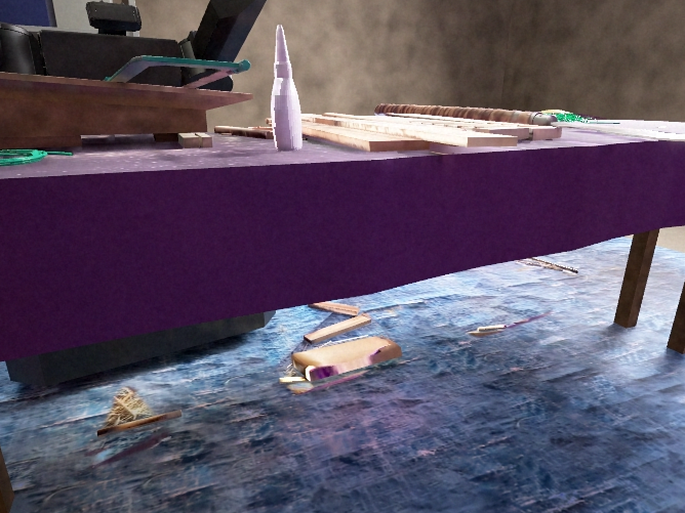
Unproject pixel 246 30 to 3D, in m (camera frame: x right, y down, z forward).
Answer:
(-0.205, -0.483, 0.963)

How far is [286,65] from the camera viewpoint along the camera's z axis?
0.467m

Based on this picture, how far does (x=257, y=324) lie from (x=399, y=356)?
14.47 inches

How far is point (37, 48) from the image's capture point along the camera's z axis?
0.892 m

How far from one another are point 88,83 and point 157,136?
129 millimetres

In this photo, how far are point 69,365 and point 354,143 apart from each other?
2.603 ft

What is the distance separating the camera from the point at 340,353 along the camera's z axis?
3.445 ft

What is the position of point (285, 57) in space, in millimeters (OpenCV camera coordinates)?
(-59, -205, 467)

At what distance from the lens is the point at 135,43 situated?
960 millimetres

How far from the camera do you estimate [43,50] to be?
0.878 m

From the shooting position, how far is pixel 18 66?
860 mm

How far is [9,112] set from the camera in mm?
478

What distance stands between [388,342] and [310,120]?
1.846 ft

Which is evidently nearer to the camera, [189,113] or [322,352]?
[189,113]

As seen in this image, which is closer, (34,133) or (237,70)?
(237,70)

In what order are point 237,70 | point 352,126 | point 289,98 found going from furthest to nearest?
point 352,126
point 289,98
point 237,70

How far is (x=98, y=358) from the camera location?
959 mm
